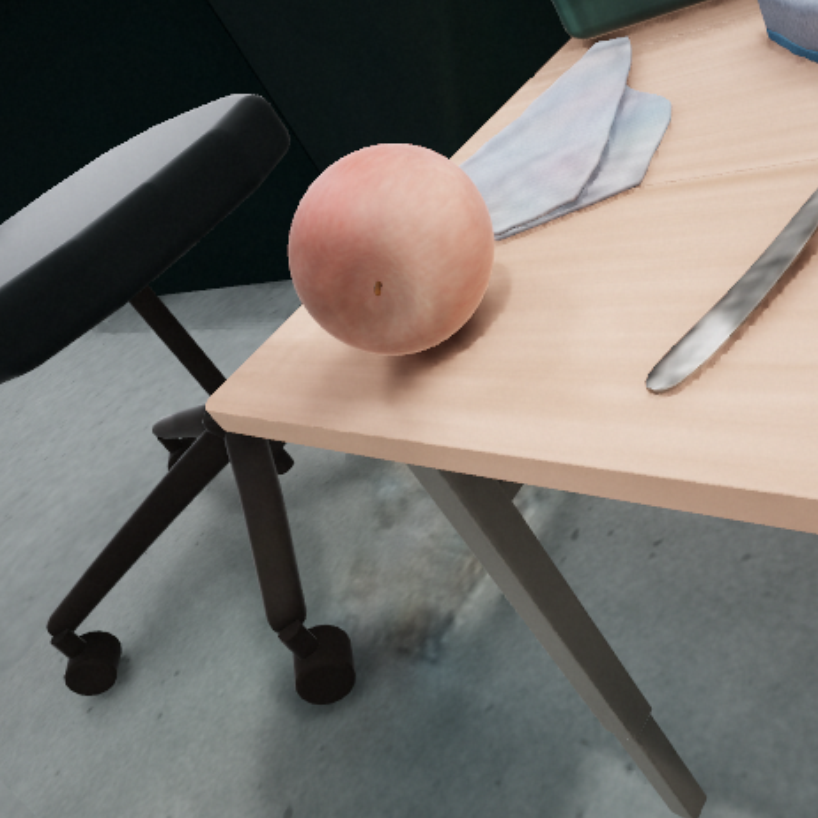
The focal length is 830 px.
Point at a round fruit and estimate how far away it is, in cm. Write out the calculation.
Pixel: (432, 254)
Edge pixels: (391, 143), (391, 355)
Apparent size = 355 - 143 = 212 px
Physical size: about 7.4 cm
Distance from the camera = focal length * physical size / apparent size = 830 * 7.4 / 212 = 29.0 cm
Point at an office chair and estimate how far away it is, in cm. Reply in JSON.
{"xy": [123, 193], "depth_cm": 75.9}
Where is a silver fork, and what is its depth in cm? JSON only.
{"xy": [801, 227], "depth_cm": 24.7}
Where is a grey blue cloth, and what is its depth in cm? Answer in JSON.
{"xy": [583, 146], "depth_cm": 37.7}
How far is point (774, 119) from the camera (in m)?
0.33
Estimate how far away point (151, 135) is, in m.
1.00
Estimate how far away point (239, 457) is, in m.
0.99
